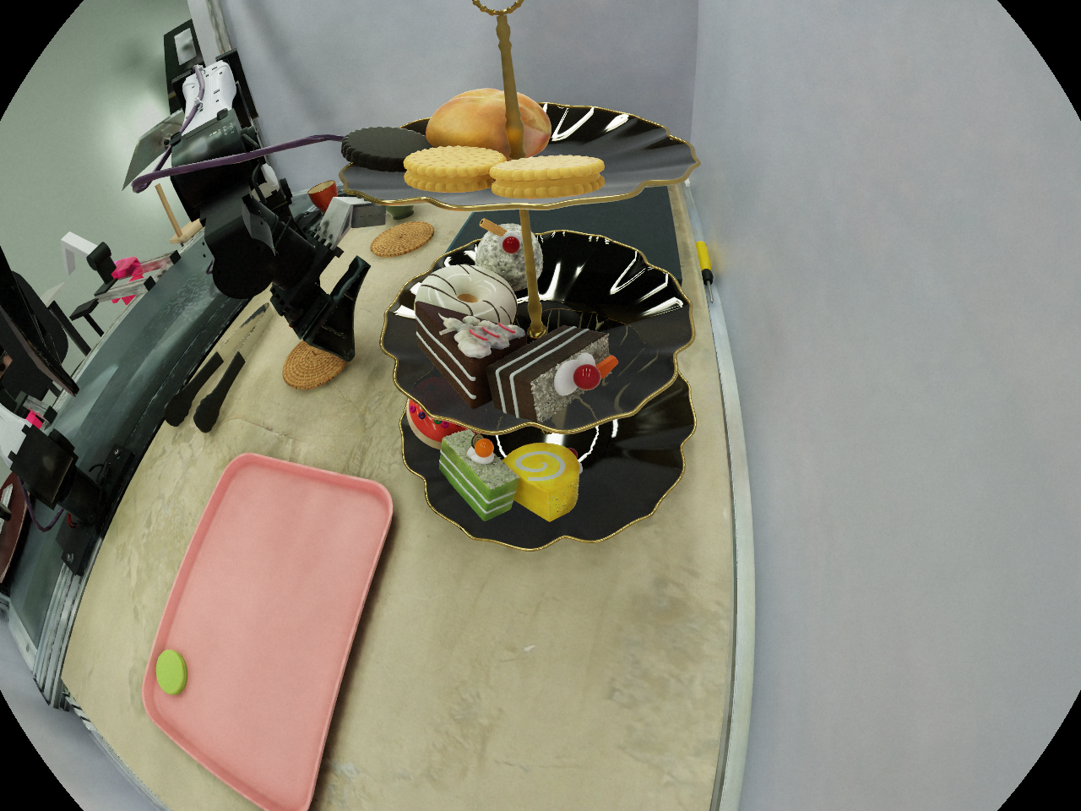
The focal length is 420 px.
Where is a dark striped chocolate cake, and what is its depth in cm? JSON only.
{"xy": [570, 365], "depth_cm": 20.9}
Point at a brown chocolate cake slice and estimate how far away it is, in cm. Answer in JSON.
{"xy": [474, 342], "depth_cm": 20.9}
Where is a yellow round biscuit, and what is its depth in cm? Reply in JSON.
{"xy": [460, 178], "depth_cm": 15.6}
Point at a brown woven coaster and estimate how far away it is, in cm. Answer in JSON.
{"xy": [385, 245], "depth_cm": 61.3}
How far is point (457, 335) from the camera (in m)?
0.22
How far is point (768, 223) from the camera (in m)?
0.32
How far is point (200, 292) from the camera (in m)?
0.64
